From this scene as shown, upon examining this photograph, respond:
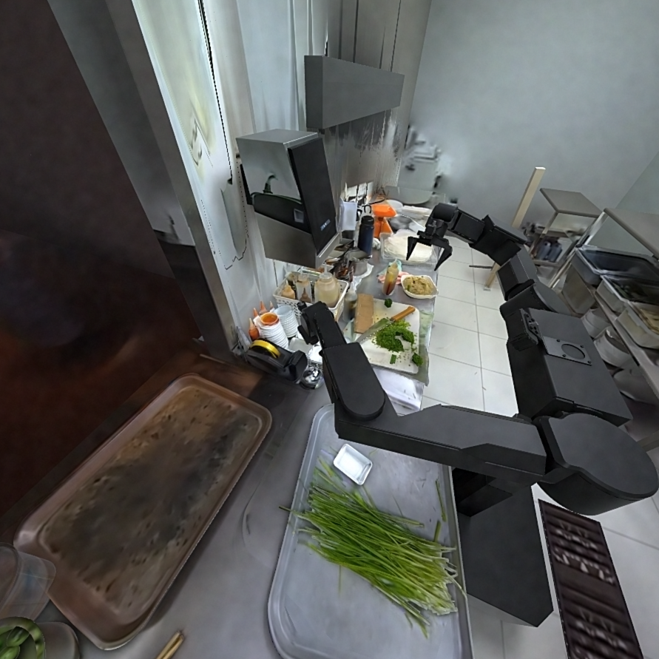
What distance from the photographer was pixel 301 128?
82.1 centimetres

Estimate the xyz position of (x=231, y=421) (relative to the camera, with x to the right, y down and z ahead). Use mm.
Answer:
(-275, 252, 744)

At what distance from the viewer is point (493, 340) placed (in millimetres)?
2131

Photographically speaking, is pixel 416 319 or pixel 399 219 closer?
pixel 416 319

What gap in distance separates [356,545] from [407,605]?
0.12 meters

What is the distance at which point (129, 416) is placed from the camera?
751 millimetres

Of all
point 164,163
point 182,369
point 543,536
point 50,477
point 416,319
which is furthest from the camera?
point 543,536

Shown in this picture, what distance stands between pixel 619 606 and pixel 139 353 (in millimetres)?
2927

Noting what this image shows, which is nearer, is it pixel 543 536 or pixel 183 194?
pixel 183 194

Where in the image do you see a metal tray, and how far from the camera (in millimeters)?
(376, 646), 478 millimeters

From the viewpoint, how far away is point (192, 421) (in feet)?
2.43

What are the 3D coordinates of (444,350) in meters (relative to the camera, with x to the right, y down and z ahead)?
(0.933, 0.148, 2.048)

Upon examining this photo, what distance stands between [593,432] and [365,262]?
976 mm

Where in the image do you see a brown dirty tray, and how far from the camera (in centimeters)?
[110, 563], 54.4 centimeters

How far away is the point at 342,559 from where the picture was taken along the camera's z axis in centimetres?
54.9

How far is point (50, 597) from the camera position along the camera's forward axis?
501 millimetres

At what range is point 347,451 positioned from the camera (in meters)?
0.69

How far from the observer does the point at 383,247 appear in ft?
4.66

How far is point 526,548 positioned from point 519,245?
115.2cm
